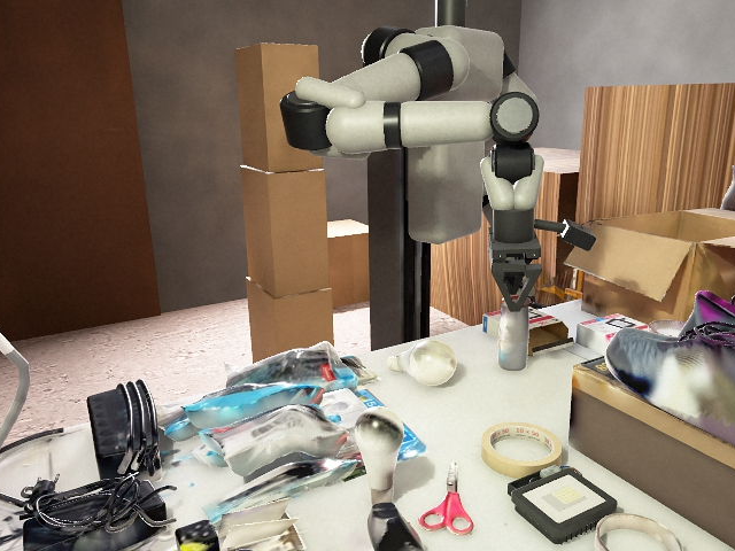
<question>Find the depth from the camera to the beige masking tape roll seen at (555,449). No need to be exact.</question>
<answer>Approximately 28in.</answer>
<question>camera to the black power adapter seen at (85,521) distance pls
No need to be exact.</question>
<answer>I'd say 22in.</answer>
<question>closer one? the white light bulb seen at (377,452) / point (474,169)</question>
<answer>Going with the white light bulb seen at (377,452).</answer>
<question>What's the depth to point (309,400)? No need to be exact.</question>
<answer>Around 31in.</answer>
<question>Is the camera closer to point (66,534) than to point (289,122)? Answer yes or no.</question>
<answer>Yes.</answer>
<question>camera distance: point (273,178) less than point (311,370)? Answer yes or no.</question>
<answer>No.</answer>
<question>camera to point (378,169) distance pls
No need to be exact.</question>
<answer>About 51in.</answer>
